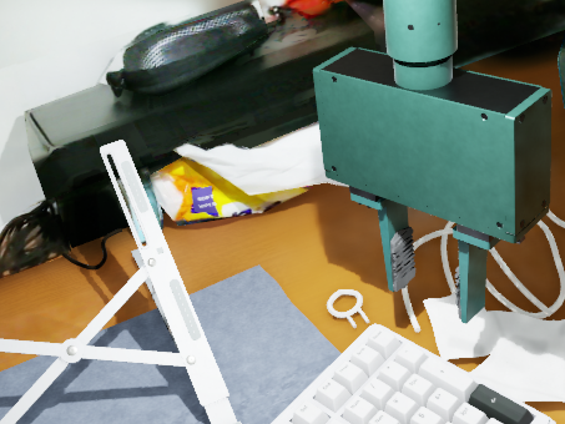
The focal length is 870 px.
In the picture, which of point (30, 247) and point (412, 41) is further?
point (30, 247)

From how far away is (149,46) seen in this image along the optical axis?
82.0cm

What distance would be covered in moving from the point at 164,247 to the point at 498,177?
27.5 cm

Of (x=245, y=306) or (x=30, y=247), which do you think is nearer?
(x=245, y=306)

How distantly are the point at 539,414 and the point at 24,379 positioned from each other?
0.399m

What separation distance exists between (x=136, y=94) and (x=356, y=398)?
36.4 centimetres

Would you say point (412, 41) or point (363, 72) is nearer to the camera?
point (412, 41)

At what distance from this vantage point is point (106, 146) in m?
0.714

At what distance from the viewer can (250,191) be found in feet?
2.592

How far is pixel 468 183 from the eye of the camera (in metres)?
0.551

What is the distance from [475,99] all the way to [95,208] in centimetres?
44.9

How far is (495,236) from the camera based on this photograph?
0.558 metres

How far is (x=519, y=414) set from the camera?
59.6cm

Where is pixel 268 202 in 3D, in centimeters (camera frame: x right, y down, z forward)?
(-1.4, -1.0, 86.3)

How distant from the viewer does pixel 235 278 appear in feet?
2.589

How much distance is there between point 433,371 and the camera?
62.8 cm

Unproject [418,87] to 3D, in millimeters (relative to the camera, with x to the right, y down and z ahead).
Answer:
(84, -78, 546)
